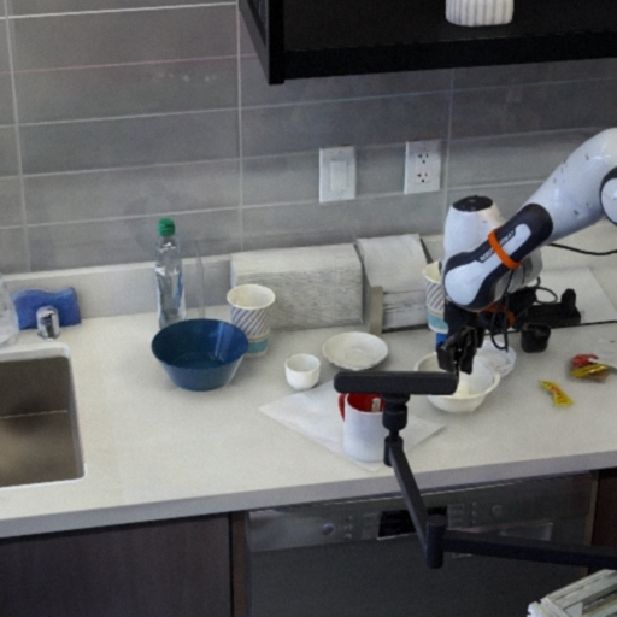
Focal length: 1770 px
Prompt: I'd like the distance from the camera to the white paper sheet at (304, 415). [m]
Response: 3.14 m

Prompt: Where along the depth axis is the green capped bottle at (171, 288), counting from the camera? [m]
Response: 3.30 m

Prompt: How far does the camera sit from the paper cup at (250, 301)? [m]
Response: 3.31 m

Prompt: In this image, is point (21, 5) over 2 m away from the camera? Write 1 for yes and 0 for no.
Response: 1

